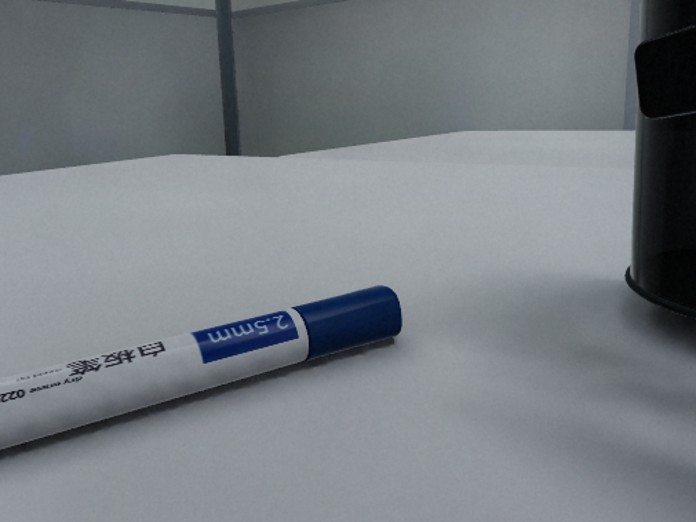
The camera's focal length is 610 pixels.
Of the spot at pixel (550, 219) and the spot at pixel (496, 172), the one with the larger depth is the spot at pixel (496, 172).
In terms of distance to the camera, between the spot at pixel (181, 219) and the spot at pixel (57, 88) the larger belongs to the spot at pixel (57, 88).
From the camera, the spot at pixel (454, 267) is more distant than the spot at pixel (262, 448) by 13 centimeters.
